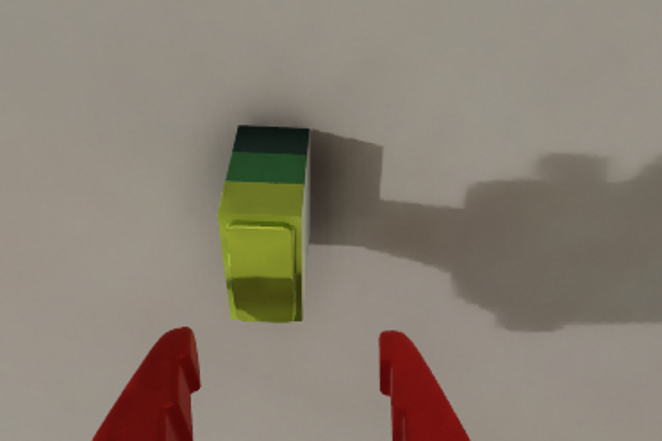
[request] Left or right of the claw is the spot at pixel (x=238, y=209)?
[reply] Left.
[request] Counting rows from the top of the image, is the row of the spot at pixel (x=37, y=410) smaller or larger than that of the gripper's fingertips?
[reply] Larger.
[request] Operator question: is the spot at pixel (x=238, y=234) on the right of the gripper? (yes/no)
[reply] No.
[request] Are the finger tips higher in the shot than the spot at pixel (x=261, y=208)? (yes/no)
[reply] No.
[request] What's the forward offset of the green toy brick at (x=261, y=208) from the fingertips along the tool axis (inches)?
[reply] 0.7 inches.
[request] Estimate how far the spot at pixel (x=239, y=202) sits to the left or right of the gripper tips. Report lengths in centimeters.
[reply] 1.0 centimeters to the left.
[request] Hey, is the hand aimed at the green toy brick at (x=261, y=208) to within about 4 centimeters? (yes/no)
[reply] Yes.
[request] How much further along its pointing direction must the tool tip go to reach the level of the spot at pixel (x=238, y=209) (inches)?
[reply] 0.7 inches.
